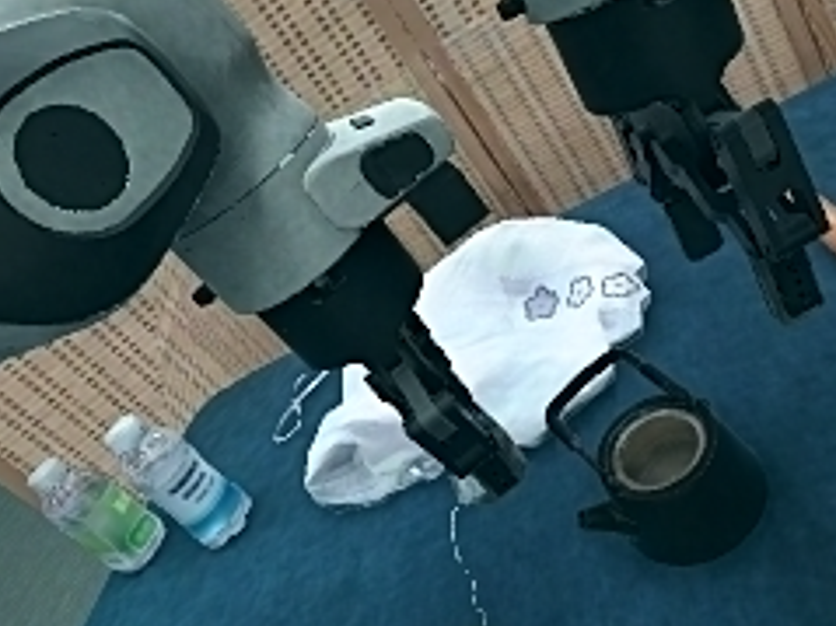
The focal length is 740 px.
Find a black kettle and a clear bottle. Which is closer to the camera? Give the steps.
Black kettle: pixel (655, 473), depth: about 49.7 cm
Clear bottle: pixel (190, 491), depth: about 70.7 cm
Comparison: 49.7 < 70.7
Closer to the camera: black kettle
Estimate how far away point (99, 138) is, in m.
0.22
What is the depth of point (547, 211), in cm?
121.7
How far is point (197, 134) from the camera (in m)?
0.25
